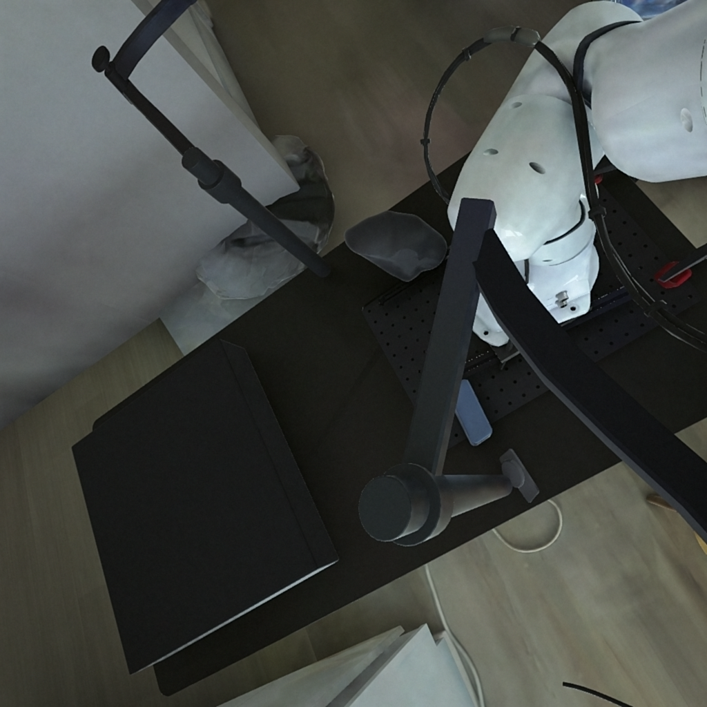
1. What's the range from the camera to the blue rectangular block at (477, 420) in inches? Round it. Write numbers in words.
Thirty inches.
2. How far back from the lens is the surface at (688, 468) in inches? Round it. Write numbers in words.
Ten inches.
3. Please report the distance between the lens and the surface at (411, 559). Report lengths in inches. Round it. Write numbers in words.
Thirty-two inches.
4. How much further from the camera does the surface at (464, 116) appear to be than the surface at (85, 78) in inches? Round it. Write numbers in words.
Twenty-three inches.
5. Depth estimate for the surface at (0, 37), please. Report lengths in inches. Round it. Write numbers in words.
Forty-two inches.
